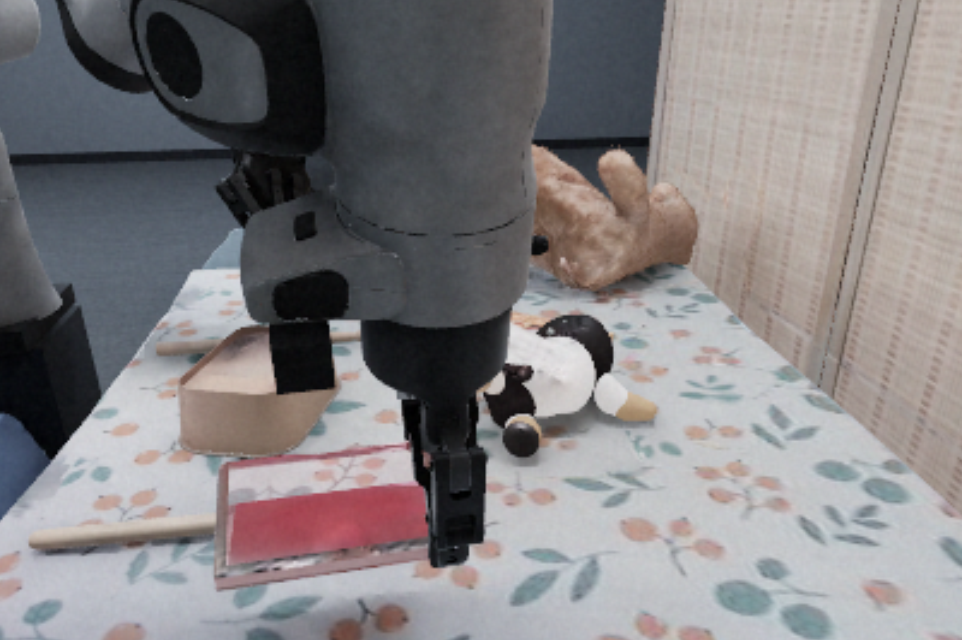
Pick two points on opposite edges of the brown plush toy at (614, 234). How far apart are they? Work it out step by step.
Actual size ≈ 17.0 cm
Edges: (613, 280), (616, 151)
Apparent size = √((616 - 613)² + (280 - 151)²) = 129 px
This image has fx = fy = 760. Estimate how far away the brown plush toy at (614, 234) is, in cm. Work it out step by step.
Depth = focal length · actual size / apparent size = 760 · 17.0 / 129 = 100.2 cm
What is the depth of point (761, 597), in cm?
51.0
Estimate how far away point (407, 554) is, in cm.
42.4
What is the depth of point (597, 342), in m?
0.737
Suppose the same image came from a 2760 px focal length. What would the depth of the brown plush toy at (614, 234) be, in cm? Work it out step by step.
Depth = focal length · actual size / apparent size = 2760 · 17.0 / 129 = 363.7 cm
